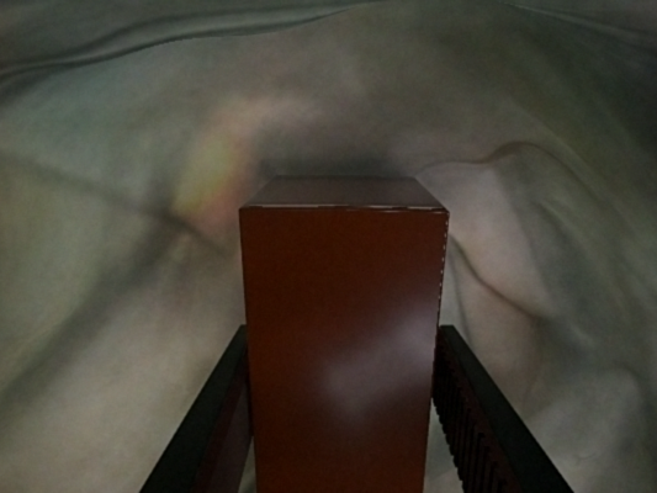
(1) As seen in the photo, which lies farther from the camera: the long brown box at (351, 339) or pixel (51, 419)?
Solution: pixel (51, 419)
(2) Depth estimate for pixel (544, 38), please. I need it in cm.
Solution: 9 centimeters
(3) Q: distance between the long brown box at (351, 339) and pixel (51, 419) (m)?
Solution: 0.12 meters
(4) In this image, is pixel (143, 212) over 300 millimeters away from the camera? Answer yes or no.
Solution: no
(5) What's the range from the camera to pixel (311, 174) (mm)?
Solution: 148 millimeters
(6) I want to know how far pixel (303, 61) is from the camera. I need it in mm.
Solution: 123 millimeters
